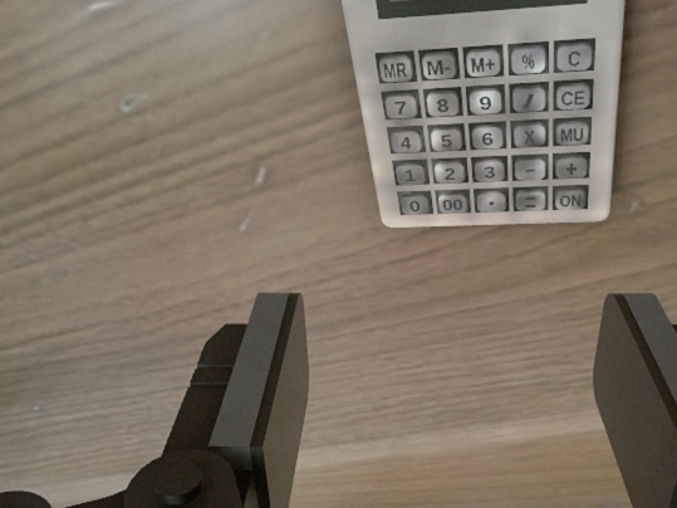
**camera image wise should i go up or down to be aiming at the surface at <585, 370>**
down

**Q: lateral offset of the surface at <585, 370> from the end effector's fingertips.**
right: 1.8 in

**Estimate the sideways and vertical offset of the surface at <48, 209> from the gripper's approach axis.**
left: 4.2 in, down: 0.7 in

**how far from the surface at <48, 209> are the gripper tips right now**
around 5.4 in

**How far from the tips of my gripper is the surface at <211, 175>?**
around 3.8 in

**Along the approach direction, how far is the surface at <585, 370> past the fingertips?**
around 3.1 in

